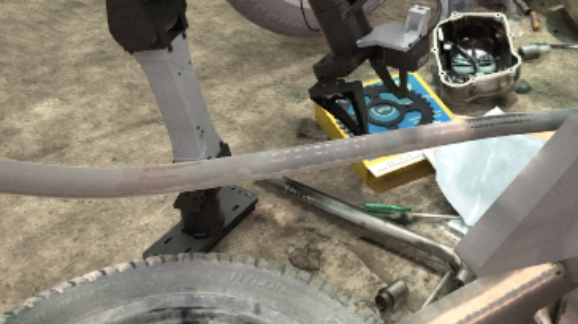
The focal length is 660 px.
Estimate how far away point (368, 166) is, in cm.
114.1
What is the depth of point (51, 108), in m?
1.379
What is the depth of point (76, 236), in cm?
106.0
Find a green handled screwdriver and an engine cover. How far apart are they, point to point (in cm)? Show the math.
Green handled screwdriver: pixel (380, 210), depth: about 107.7 cm
Engine cover: pixel (463, 45), depth: about 151.9 cm
Difference in the image plane: about 35.8 cm
Depth difference = 151.9 - 107.7 = 44.2 cm
Straight-line distance = sqrt(difference in the image plane^2 + depth difference^2) = sqrt(35.8^2 + 44.2^2) = 56.9 cm
